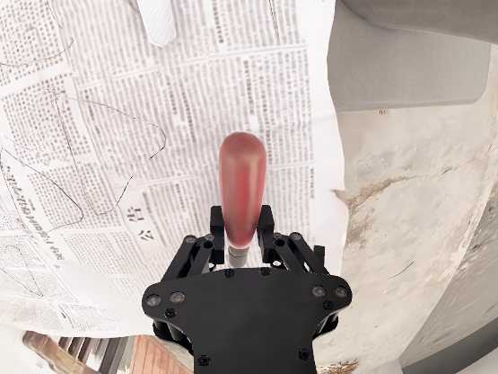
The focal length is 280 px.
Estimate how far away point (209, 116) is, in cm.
15.7
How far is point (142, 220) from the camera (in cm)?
18.8
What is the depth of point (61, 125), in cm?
15.3
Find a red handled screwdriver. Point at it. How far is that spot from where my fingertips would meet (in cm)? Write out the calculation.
Where the fingertips would meet: pixel (240, 218), depth ≈ 16.7 cm
Red handled screwdriver: pixel (244, 188), depth ≈ 13.4 cm
Forward = object depth − fingertip depth = 13.4 − 16.7 = -3.3 cm
Right of the fingertips ≈ 0.1 cm
Down from the fingertips ≈ -2.2 cm
Distance = √(forward² + right² + down²) = √((-3.3)² + 0.1² + (-2.2)²) = 4.0 cm
